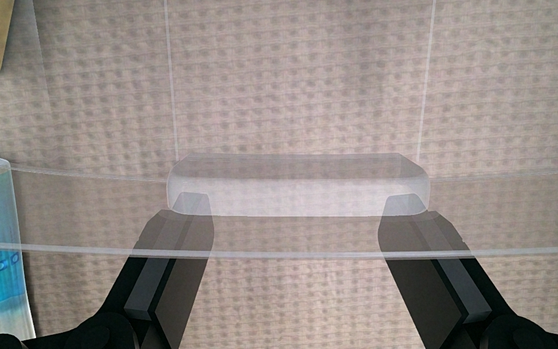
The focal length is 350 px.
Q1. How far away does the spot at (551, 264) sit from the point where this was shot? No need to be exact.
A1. Approximately 11 inches

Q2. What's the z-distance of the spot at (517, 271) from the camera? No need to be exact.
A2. Approximately 11 inches

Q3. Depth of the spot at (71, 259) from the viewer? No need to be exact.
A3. Approximately 11 inches

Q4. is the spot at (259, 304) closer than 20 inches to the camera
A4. Yes

